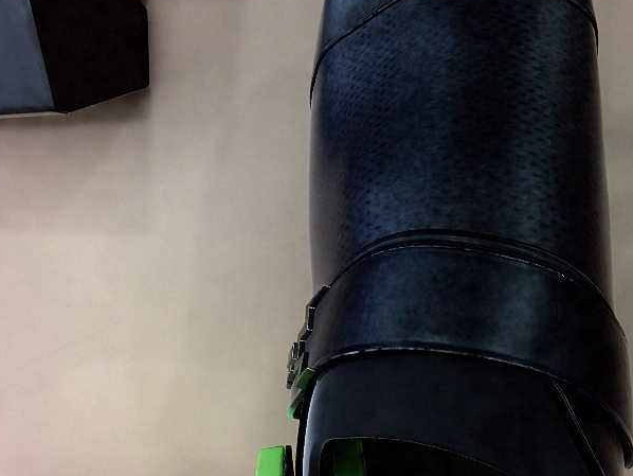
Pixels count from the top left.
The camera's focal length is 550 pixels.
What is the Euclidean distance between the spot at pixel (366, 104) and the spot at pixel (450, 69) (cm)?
2.3 cm.

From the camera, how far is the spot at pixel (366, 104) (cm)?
14.4 cm.

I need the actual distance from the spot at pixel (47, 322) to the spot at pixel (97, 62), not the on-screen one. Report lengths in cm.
16.6 cm.

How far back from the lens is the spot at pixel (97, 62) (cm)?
25.3 cm.

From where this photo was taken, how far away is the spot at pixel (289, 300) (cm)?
27.4 cm.

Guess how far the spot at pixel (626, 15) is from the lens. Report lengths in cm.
21.4 cm.

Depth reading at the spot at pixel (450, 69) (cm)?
13.2 cm.

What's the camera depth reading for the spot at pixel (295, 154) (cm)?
26.6 cm.

